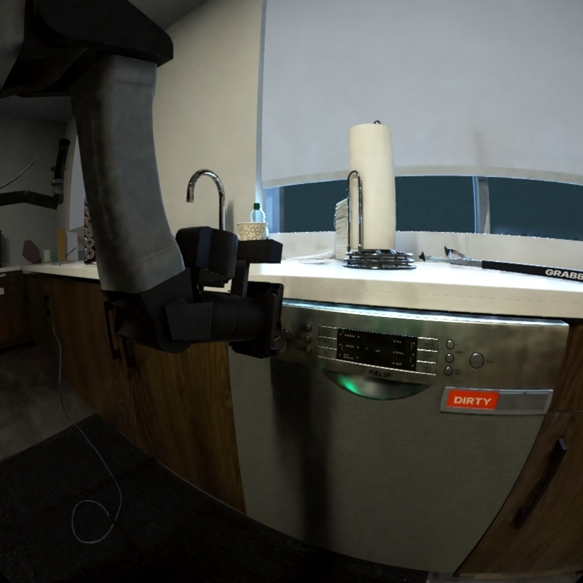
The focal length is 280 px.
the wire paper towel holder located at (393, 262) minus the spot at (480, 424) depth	211 mm
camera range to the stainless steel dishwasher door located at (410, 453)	384 mm
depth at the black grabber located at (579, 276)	322 mm
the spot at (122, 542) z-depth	553 mm
